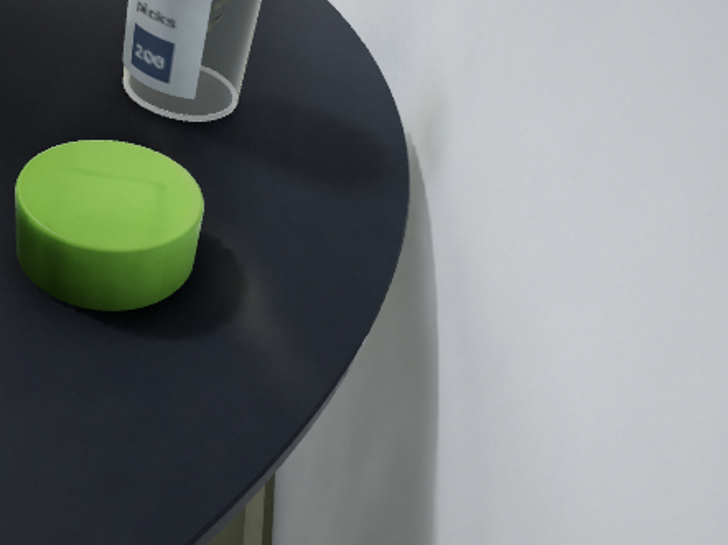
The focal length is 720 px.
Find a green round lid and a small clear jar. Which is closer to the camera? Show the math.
Green round lid: at (79, 228), depth: about 18.0 cm
Small clear jar: at (163, 41), depth: about 25.0 cm
Comparison: 18.0 < 25.0
Closer: green round lid
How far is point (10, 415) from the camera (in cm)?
16.2
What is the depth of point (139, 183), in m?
0.200
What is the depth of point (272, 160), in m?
0.268
